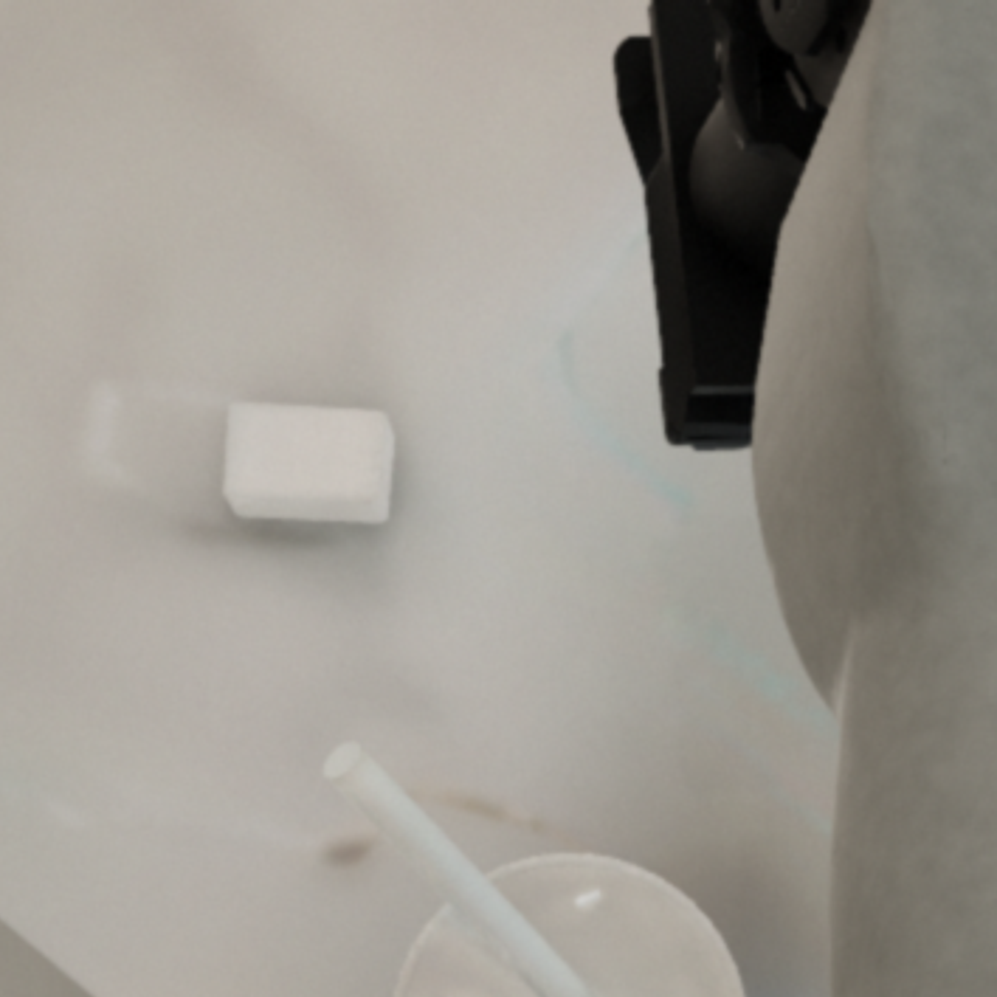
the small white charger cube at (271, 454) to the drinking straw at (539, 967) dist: 25 cm.
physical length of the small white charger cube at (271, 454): 6 cm.
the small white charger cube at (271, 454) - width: 4 cm.
